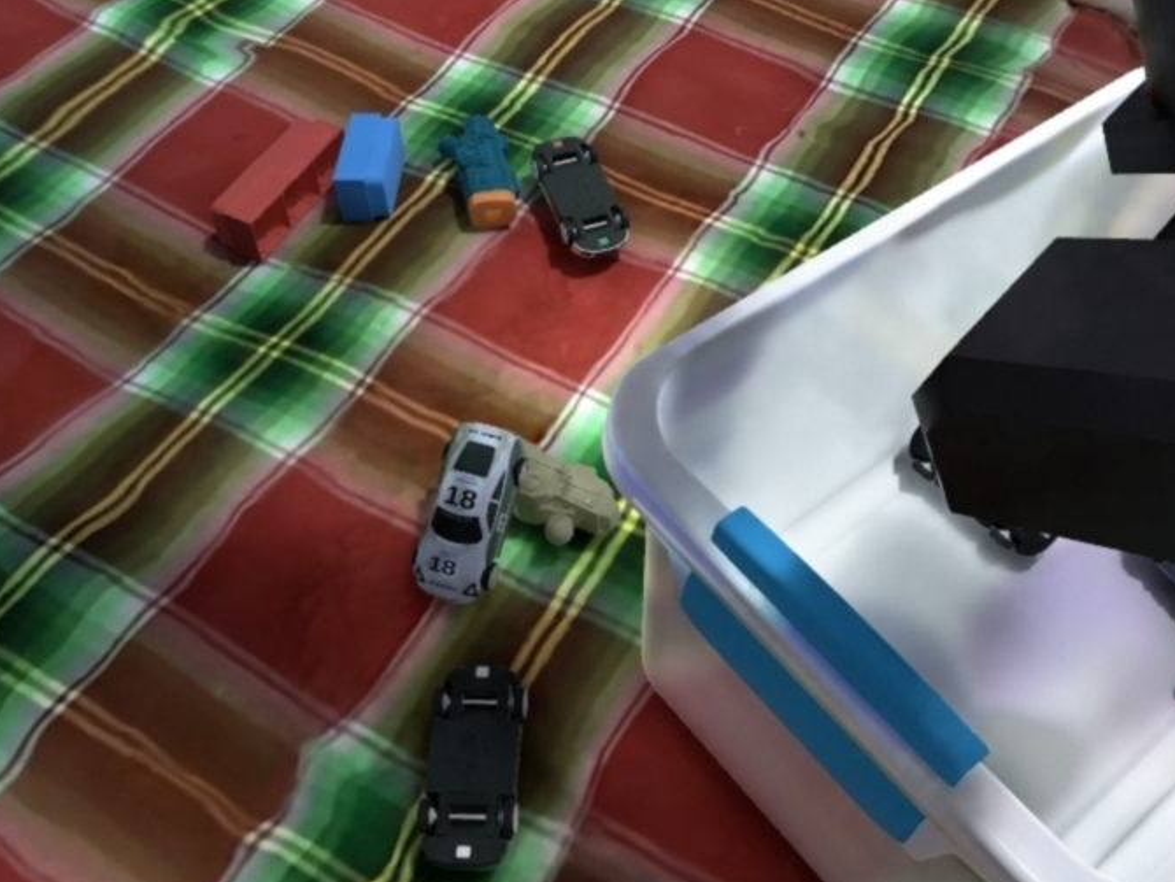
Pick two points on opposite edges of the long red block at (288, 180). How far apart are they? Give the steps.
Physical size ≈ 7.1 cm
Edges: (226, 243), (341, 128)
Size in the image = √((341 − 226)² + (243 − 128)²) = 163 px
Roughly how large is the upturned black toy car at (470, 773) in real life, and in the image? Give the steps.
Physical size ≈ 6.0 cm
Edges: (462, 869), (480, 664)
Size in the image = √((480 − 462)² + (869 − 664)²) = 206 px
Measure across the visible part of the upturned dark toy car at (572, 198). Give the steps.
Physical size ≈ 2.7 cm
Edges: (550, 209), (608, 183)
Size in the image = √((608 − 550)² + (209 − 183)²) = 64 px
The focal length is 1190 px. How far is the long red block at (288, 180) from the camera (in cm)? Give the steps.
Depth = focal length × physical size ÷ size in the image = 1190 × 7.1 ÷ 163 = 51.8 cm
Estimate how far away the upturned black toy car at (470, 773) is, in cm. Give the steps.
Depth = focal length × physical size ÷ size in the image = 1190 × 6.0 ÷ 206 = 34.7 cm
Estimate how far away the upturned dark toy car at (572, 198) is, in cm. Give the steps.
Depth = focal length × physical size ÷ size in the image = 1190 × 2.7 ÷ 64 = 50.2 cm
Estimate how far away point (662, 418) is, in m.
0.301
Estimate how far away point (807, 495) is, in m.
0.406
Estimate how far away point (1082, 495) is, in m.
0.167
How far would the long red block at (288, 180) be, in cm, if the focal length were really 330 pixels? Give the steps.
Depth = focal length × physical size ÷ size in the image = 330 × 7.1 ÷ 163 = 14.4 cm
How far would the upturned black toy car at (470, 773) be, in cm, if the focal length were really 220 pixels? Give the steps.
Depth = focal length × physical size ÷ size in the image = 220 × 6.0 ÷ 206 = 6.4 cm
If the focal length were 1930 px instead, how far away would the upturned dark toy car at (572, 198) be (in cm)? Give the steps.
Depth = focal length × physical size ÷ size in the image = 1930 × 2.7 ÷ 64 = 81.4 cm
